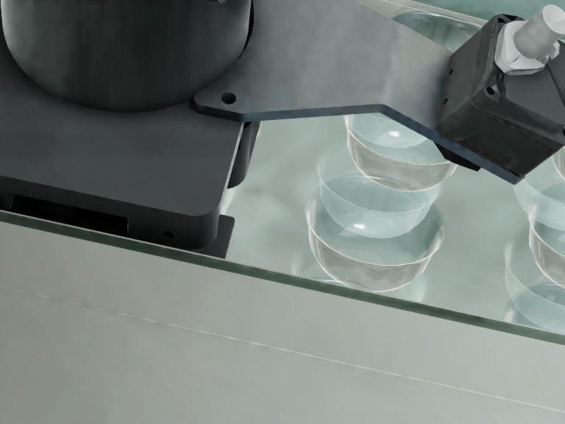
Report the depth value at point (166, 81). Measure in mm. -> Looks like 352 mm.
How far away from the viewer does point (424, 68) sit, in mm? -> That's 373 mm.
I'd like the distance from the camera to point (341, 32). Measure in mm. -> Close to 373 mm.
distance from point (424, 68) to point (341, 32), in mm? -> They're about 21 mm apart.
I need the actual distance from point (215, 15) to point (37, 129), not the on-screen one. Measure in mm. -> Just about 47 mm.
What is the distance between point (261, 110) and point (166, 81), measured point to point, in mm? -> Best guess: 22 mm.
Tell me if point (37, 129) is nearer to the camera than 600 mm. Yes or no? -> Yes
